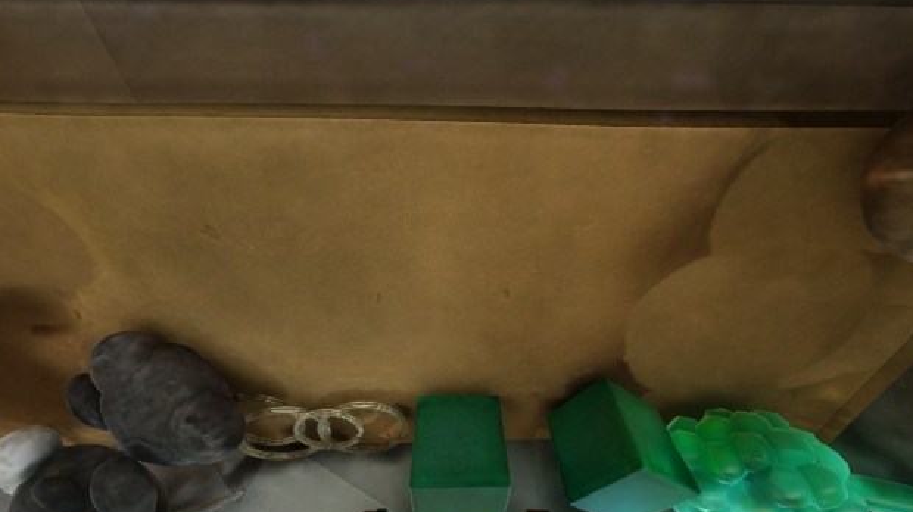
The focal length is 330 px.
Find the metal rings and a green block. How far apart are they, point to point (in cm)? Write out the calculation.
Metal rings: pixel (336, 409), depth ~ 11.9 cm
Green block: pixel (470, 484), depth ~ 9.7 cm
Gap across the image ~ 4.8 cm
Depth gap = 11.9 - 9.7 = 2.2 cm
Straight-line distance = sqrt(gap across the image**2 + depth gap**2) = sqrt(4.8**2 + 2.2**2) = 5.3 cm
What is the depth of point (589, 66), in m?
0.07
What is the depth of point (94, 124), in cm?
7.0
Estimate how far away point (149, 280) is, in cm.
9.4
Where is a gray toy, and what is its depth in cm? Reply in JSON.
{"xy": [53, 509], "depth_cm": 8.5}
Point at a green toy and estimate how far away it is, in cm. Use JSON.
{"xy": [756, 452], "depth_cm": 10.0}
